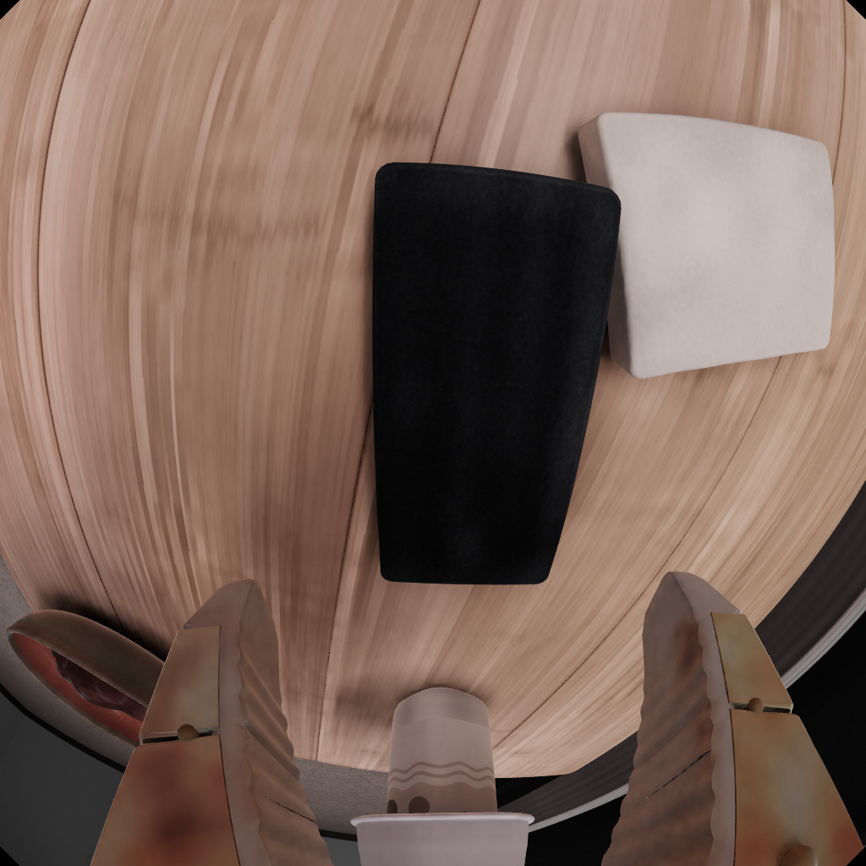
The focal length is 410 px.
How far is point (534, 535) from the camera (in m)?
0.13
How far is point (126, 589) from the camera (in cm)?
19.4
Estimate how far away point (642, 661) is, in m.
0.22
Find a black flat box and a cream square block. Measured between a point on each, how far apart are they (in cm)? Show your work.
Black flat box: at (450, 254), depth ~ 8.9 cm
Cream square block: at (744, 239), depth ~ 8.9 cm
Gap across the image ~ 9.0 cm
Depth gap = 8.9 - 8.9 = 0.0 cm
Straight-line distance = sqrt(gap across the image**2 + depth gap**2) = sqrt(9.0**2 + 0.0**2) = 9.0 cm
